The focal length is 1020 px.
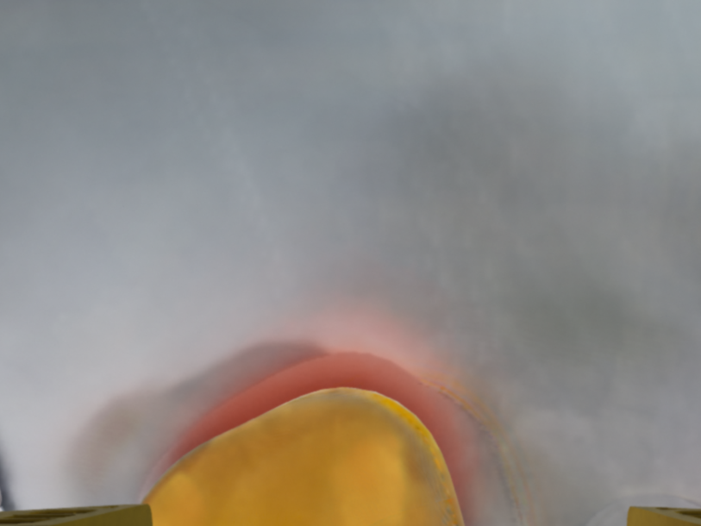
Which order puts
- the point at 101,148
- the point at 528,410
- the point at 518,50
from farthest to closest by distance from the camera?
1. the point at 528,410
2. the point at 101,148
3. the point at 518,50

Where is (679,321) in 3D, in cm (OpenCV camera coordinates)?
(13.5, 2.4, 40.9)

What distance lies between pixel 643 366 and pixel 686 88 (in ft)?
0.388

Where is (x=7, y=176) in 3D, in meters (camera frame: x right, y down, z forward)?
(-0.132, -0.033, 0.403)

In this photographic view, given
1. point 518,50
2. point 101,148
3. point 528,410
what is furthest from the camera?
point 528,410

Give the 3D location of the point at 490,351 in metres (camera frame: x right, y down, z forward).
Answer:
(0.058, 0.037, 0.421)

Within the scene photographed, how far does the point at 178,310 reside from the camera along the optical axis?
16.61 inches

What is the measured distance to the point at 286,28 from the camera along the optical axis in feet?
1.221

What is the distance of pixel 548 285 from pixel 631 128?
0.071m

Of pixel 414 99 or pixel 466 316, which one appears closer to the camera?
pixel 414 99

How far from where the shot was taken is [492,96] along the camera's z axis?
37.7 cm

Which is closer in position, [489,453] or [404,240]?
[404,240]

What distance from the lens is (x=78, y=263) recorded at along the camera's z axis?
416 millimetres

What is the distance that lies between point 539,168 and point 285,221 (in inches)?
3.98

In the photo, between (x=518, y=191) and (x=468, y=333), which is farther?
(x=468, y=333)

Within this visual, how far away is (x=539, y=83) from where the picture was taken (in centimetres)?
37.4

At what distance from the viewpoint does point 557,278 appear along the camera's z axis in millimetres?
405

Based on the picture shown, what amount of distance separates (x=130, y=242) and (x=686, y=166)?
22.0 cm

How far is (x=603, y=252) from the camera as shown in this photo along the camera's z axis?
399mm

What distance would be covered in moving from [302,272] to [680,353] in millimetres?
160

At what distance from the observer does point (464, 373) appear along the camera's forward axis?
1.396 feet

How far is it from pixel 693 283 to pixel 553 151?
8.2 centimetres

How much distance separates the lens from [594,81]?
0.372 metres
